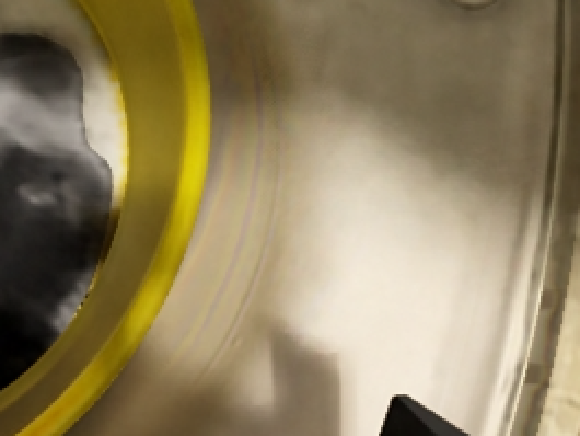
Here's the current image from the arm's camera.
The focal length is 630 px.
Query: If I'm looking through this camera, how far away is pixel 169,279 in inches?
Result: 8.6 inches
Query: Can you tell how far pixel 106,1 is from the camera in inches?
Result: 11.3 inches
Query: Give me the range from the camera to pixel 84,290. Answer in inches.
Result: 11.0 inches
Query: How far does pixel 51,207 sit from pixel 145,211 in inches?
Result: 1.9 inches
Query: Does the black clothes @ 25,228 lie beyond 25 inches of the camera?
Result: no
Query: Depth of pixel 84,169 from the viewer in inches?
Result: 11.2 inches
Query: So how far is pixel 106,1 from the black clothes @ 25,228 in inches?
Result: 4.6 inches
